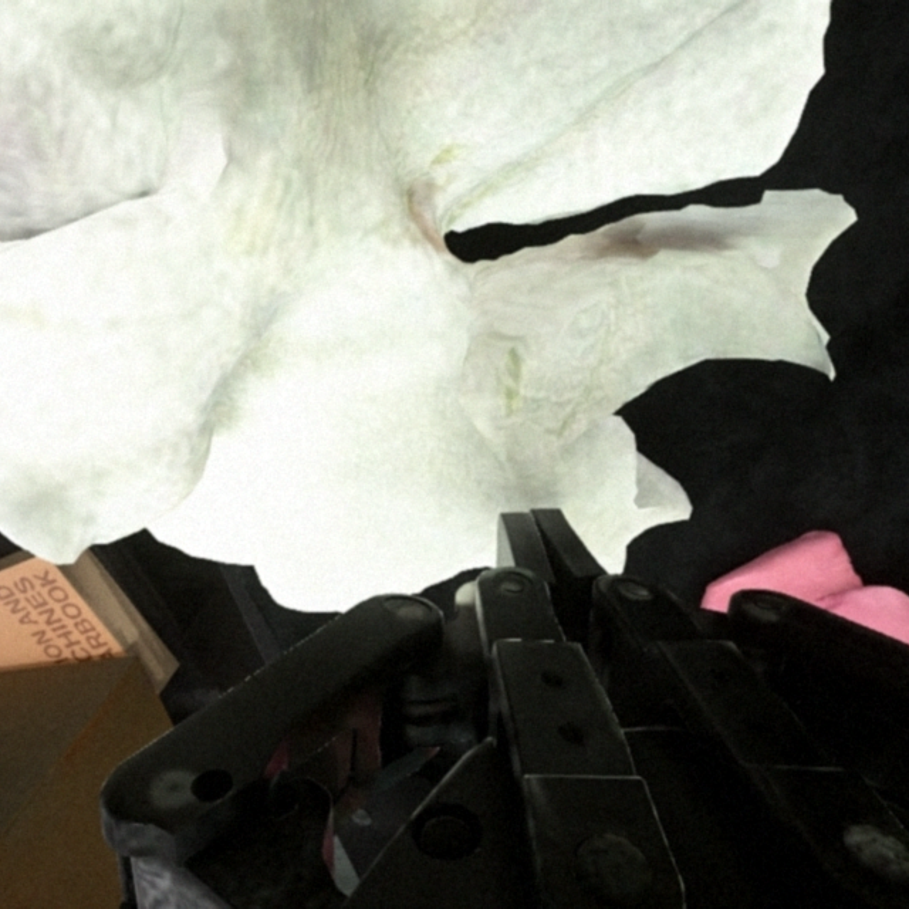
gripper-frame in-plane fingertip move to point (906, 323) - Right: 10.2 cm, up: 4.8 cm
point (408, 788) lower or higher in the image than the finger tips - Lower
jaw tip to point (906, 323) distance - 11.7 cm
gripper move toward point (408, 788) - Left: 2.4 cm, down: 14.0 cm, forward: 8.2 cm
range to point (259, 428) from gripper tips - 7.3 cm
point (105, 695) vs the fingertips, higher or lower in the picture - Lower
